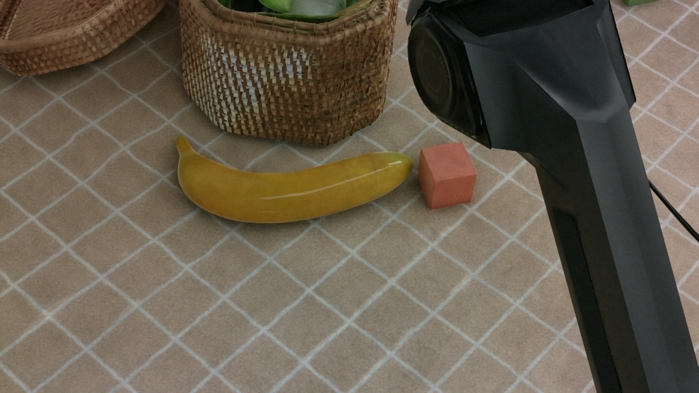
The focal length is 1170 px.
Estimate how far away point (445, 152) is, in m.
0.896
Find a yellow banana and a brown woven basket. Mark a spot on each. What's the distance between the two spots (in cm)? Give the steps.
Yellow banana: pixel (225, 199), depth ~ 86.4 cm
Brown woven basket: pixel (347, 74), depth ~ 88.9 cm
Offset across the image ~ 13.1 cm
Depth offset = 88.9 - 86.4 = 2.5 cm
Straight-line distance = sqrt(offset across the image**2 + depth offset**2) = sqrt(13.1**2 + 2.5**2) = 13.3 cm
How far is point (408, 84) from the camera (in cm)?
98.8
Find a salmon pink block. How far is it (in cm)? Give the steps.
Position in the image: (444, 168)
Opposite edges: (441, 144), (453, 205)
Size in pixels = sqrt((453 - 441)**2 + (205 - 144)**2) = 62 px
True size ~ 4.8 cm
Distance from the camera = focal length * true size / size in pixels = 1170 * 4.8 / 62 = 90.6 cm
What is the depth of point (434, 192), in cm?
88.6
